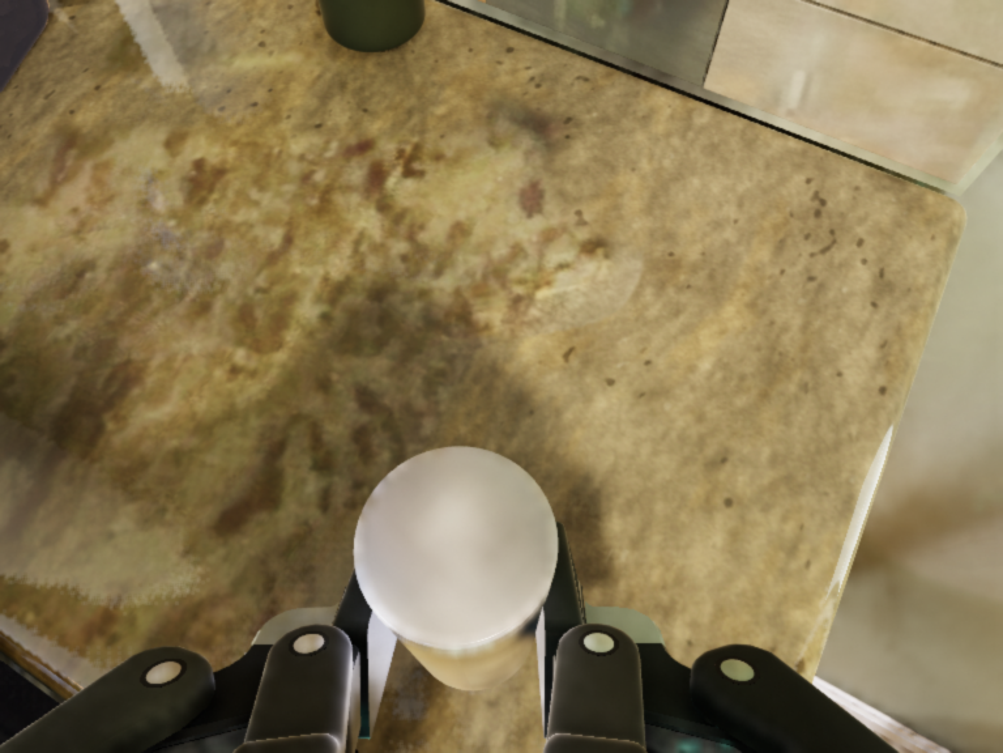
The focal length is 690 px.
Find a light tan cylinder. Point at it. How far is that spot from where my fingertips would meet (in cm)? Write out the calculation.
Where the fingertips would meet: at (468, 562), depth ≈ 14.7 cm
Light tan cylinder: at (447, 594), depth ≈ 10.1 cm
Ahead = object depth − fingertip depth = 10.1 − 14.7 = -4.6 cm
Right of the fingertips ≈ -0.1 cm
Down from the fingertips ≈ -0.8 cm
Straight-line distance = √(ahead² + right² + down²) = √((-4.6)² + (-0.1)² + (-0.8)²) = 4.7 cm
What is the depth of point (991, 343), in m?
0.33
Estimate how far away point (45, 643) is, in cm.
19.3
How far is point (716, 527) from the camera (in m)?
0.21
